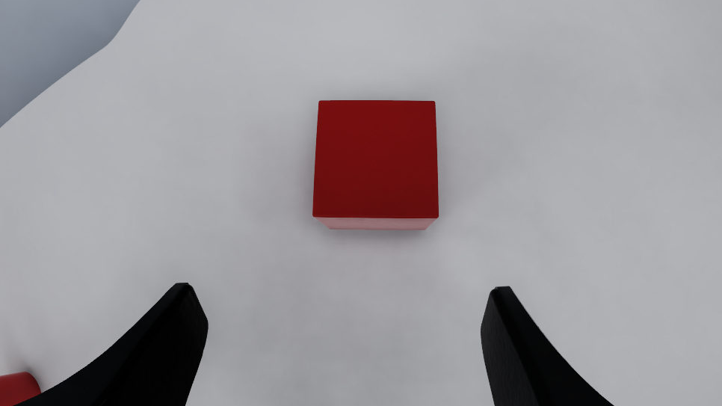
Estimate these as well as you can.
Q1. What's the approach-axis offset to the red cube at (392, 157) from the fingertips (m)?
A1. 0.056 m.

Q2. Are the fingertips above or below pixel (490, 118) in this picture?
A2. Below.

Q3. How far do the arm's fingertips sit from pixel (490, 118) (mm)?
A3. 135 mm.

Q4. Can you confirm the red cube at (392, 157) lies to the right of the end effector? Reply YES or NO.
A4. YES.

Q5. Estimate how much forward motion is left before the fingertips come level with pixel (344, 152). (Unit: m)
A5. 0.057 m.

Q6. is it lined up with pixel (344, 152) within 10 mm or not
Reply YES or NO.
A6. NO.

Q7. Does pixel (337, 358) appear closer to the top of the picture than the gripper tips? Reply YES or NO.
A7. NO.

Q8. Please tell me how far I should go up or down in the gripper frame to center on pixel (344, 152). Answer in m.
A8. 0.023 m up.

